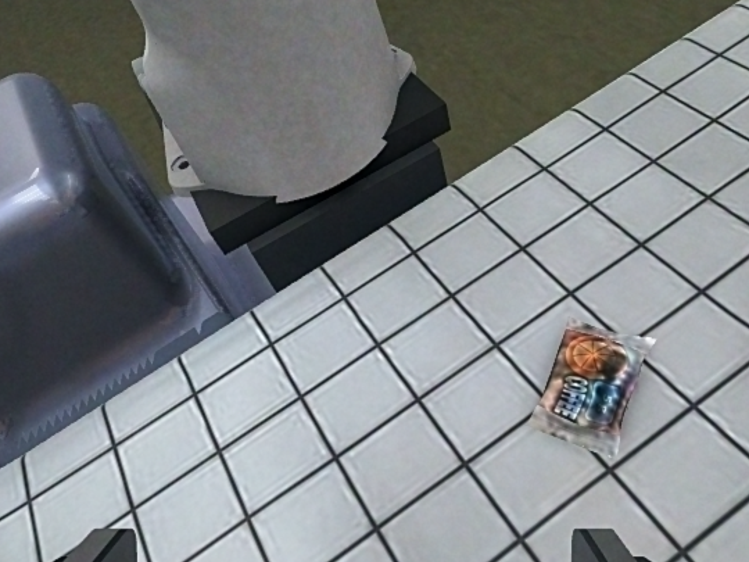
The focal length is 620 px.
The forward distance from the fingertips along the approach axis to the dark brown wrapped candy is 14.8 centimeters.
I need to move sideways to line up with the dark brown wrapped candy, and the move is 9.1 centimeters right.
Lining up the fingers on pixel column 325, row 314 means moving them 2.6 centimeters left and 1.5 centimeters up.
